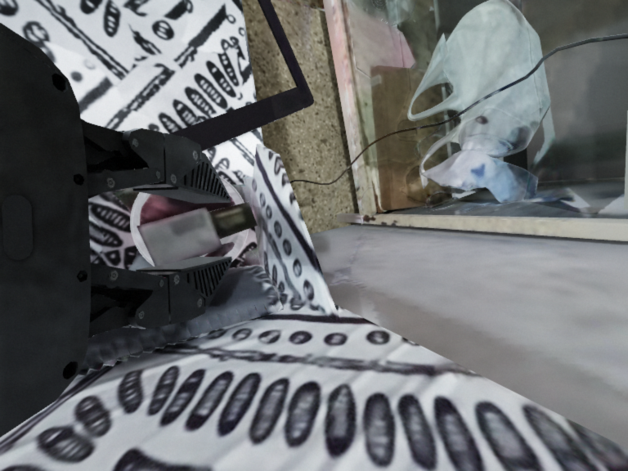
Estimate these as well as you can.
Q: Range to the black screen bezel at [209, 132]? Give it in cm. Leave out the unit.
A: 23.3
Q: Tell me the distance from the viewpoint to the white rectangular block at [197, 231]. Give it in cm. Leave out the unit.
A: 21.9
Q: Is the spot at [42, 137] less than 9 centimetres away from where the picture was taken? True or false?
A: true
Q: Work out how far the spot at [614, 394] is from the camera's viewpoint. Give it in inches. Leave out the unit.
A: 7.5
